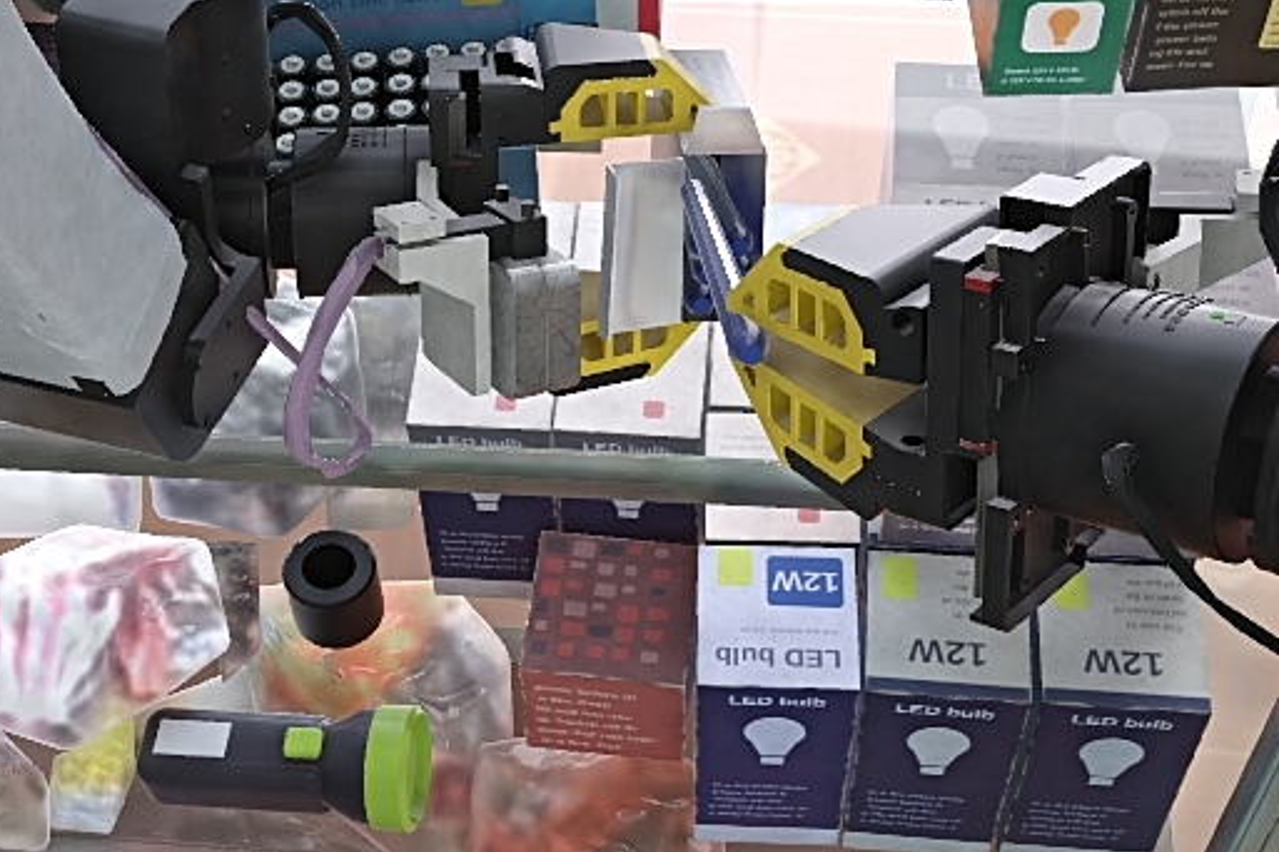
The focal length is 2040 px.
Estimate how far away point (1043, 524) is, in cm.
50.0
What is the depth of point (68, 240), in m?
0.544
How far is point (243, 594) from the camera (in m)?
1.127
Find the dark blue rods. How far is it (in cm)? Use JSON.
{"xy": [714, 260], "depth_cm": 57.7}
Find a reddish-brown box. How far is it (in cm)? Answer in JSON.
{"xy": [619, 668], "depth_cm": 102.2}
